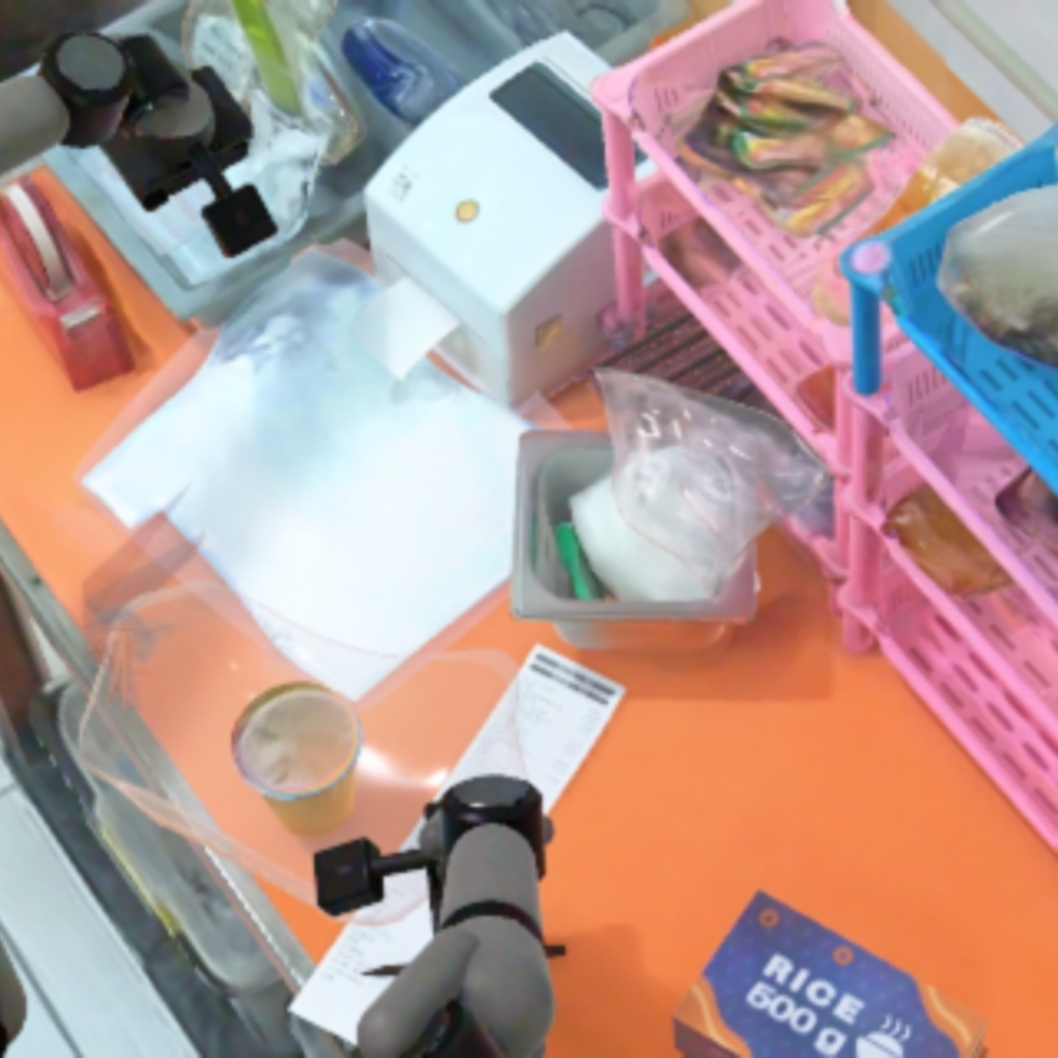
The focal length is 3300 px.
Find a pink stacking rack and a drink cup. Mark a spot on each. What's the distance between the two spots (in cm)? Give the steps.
Pink stacking rack: at (1029, 732), depth: about 239.7 cm
Drink cup: at (285, 729), depth: about 232.4 cm
Difference in the image plane: about 53.3 cm
Depth difference = 239.7 - 232.4 = 7.3 cm
Straight-line distance = sqrt(difference in the image plane^2 + depth difference^2) = sqrt(53.3^2 + 7.3^2) = 53.8 cm
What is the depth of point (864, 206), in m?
2.317
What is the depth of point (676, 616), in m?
2.362
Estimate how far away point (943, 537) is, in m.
2.265
